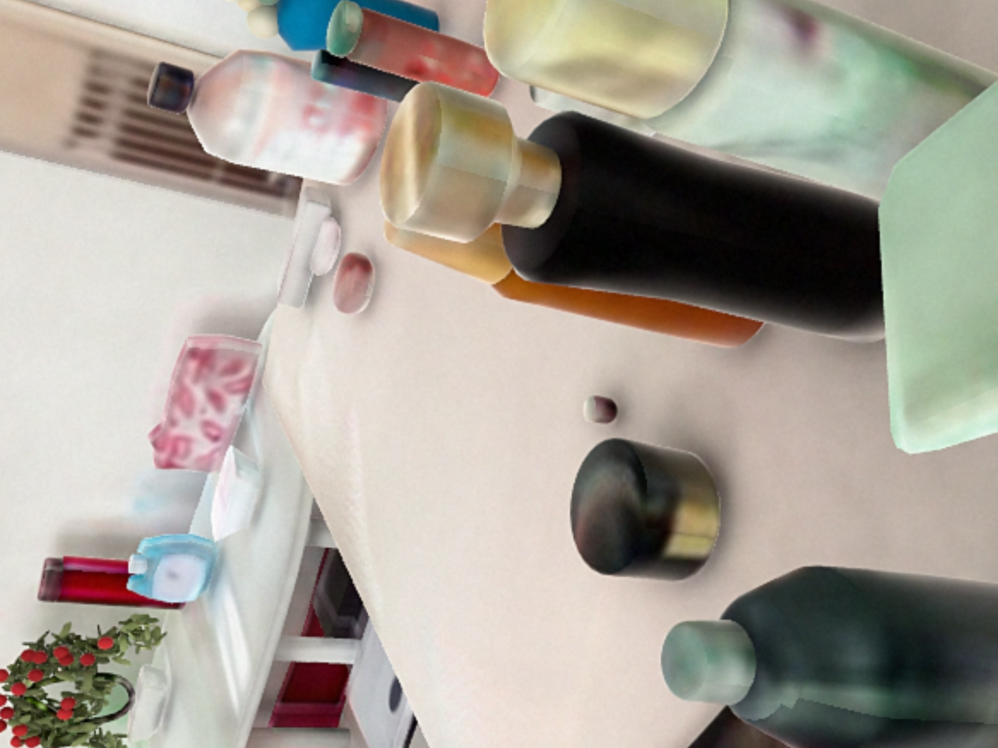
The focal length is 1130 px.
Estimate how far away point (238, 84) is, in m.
0.757
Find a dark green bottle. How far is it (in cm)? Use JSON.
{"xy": [889, 694], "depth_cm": 19.9}
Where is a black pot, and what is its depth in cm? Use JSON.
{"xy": [630, 492], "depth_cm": 39.2}
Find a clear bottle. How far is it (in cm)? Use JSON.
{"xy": [250, 93], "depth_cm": 75.8}
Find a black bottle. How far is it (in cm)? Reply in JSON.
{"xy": [718, 223], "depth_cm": 30.5}
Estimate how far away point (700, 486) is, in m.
0.398
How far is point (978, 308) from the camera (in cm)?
19.2
